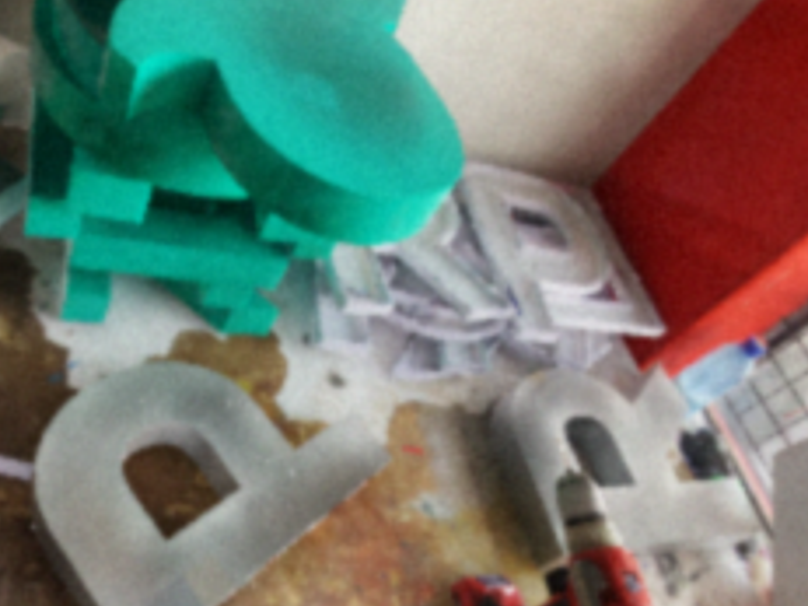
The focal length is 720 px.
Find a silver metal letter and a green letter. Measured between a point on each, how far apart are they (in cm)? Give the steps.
Silver metal letter: pixel (155, 404), depth ≈ 71.9 cm
Green letter: pixel (75, 103), depth ≈ 59.9 cm
Difference across the image ≈ 27.7 cm
Depth difference = 71.9 - 59.9 = 12.0 cm
Total distance = sqrt(difference across the image^2 + depth difference^2) = sqrt(27.7^2 + 12.0^2) = 30.2 cm
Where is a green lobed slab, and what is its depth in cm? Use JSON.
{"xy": [341, 96], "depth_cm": 55.0}
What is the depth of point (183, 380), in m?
0.749
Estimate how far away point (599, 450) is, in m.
0.951
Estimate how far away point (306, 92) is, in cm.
53.5
